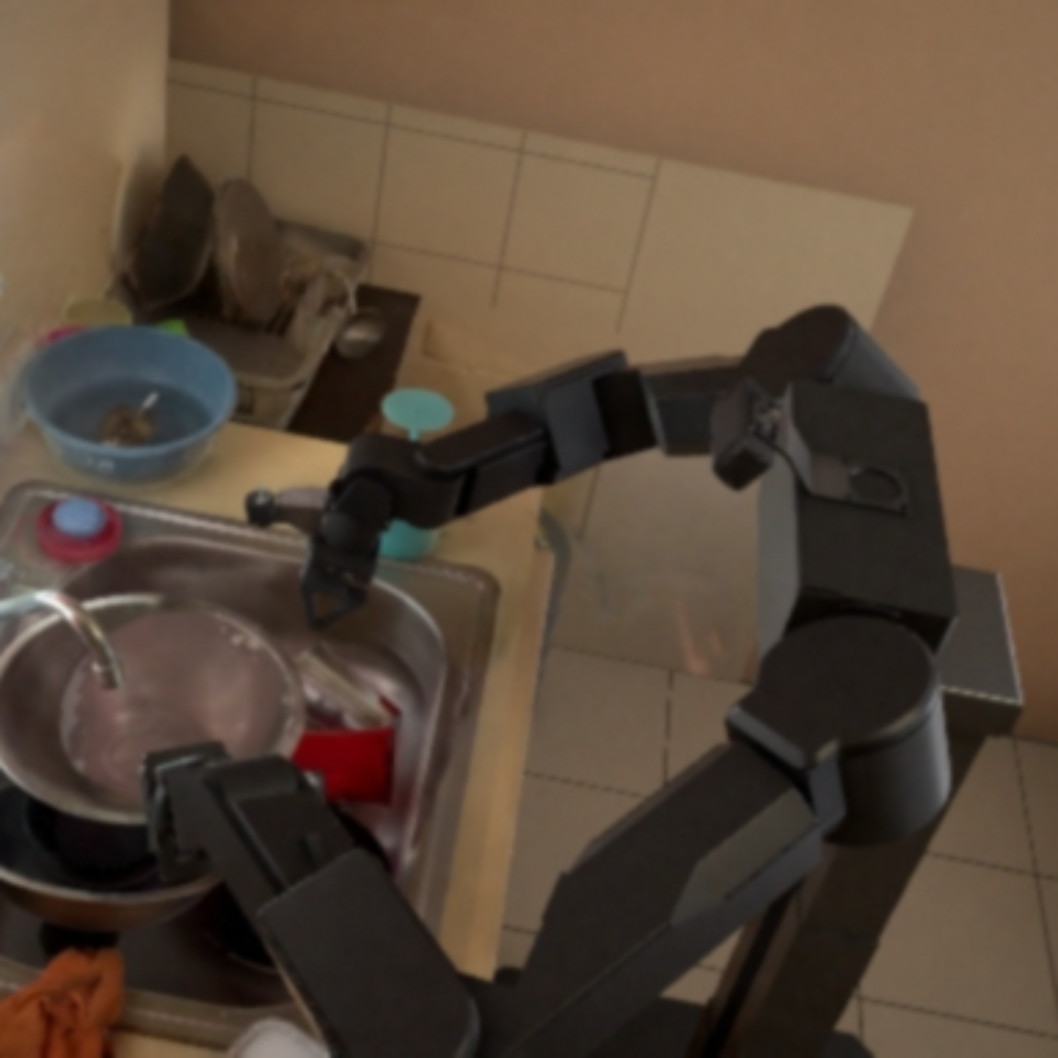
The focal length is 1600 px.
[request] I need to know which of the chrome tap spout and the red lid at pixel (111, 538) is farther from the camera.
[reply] the red lid
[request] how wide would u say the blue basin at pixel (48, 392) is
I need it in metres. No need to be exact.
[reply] 0.2 meters
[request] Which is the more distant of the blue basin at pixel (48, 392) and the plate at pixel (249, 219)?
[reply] the plate
